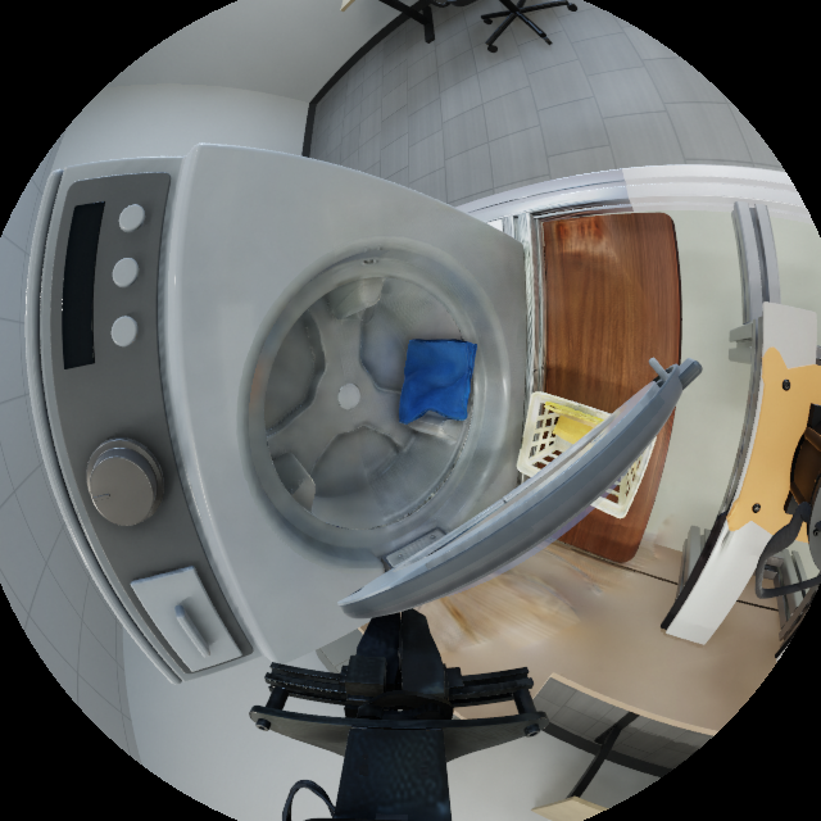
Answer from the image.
I'm aiming for the blue rag seen at (427,381): left or right from here?
Answer:
Right
I'm aiming for the point at (422,285): left or right from here?
Answer:
Right
I'm aiming for the white plastic basket seen at (563,445): left or right from here?
Answer:
Right
I'm aiming for the point at (317,594): left or right from here?
Answer:
Left
I'm aiming for the point at (178,598): left or right from here?
Answer:
Left
Find the distance between the white plastic basket seen at (563,445) and the camera.
Answer:
Around 0.361 meters
Forward distance along the gripper's pointing direction, fingertips to the blue rag seen at (427,381)?
Answer:
Around 0.239 meters
